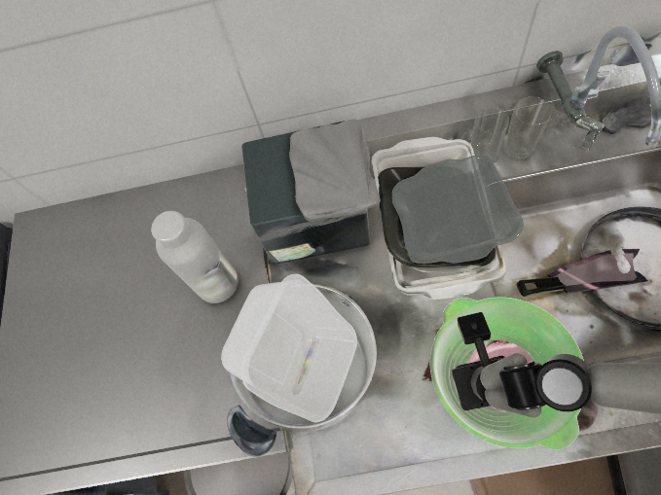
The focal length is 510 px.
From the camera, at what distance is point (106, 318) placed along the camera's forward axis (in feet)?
3.621

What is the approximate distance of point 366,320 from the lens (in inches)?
36.20

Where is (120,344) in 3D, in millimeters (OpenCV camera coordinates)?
(-446, 206, 1074)

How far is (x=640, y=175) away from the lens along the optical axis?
4.003 ft

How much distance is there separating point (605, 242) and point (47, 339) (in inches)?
49.53

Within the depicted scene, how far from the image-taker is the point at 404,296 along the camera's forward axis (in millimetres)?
1062

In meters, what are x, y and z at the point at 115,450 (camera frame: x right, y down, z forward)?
(-0.417, 0.394, 0.982)

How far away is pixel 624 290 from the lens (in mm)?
1131

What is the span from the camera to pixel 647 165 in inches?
46.76

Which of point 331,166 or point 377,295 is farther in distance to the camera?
point 377,295

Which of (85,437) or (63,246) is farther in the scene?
(63,246)

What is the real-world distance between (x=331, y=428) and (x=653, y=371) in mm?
557

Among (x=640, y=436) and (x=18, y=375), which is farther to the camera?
(x=18, y=375)

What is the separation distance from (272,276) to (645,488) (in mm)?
1280

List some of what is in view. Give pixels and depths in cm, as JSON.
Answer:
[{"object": "grey plastic lid", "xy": [462, 196], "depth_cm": 104.2}, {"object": "white plastic bin", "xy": [284, 329], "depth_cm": 98.1}, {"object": "kitchen utensil", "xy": [591, 270], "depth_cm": 114.2}]

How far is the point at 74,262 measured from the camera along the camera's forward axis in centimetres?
117.4

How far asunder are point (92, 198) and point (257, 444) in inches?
29.72

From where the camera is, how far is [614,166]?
1.168 meters
